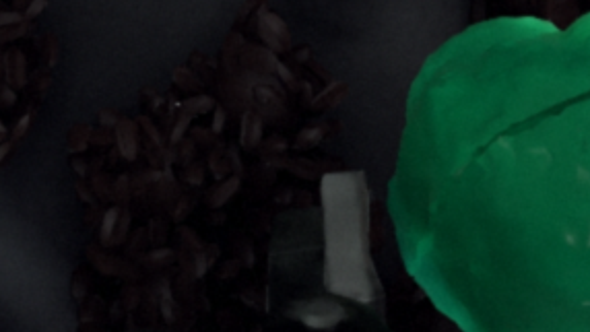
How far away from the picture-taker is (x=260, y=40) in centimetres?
24.3

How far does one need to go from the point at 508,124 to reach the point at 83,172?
14.0 centimetres

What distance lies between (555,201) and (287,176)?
0.397ft

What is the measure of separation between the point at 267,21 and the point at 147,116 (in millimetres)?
36

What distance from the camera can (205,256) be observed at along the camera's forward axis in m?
0.250

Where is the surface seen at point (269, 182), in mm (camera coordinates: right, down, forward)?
(-6, 4, 253)

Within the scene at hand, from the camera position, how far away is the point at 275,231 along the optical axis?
149 millimetres

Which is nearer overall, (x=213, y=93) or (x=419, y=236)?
(x=419, y=236)

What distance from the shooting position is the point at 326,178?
157 millimetres

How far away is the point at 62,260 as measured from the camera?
278 mm

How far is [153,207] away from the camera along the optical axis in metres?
0.250

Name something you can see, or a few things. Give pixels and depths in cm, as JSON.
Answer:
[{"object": "green toy vegetable", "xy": [516, 238], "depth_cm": 14.2}]

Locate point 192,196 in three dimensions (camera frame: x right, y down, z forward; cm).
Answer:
(-2.2, 0.7, 25.0)

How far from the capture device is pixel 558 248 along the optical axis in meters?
0.140

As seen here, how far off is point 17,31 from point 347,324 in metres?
0.142

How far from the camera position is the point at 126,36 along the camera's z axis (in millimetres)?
265

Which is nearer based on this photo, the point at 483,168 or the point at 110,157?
the point at 483,168

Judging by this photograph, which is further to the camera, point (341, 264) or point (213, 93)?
point (213, 93)
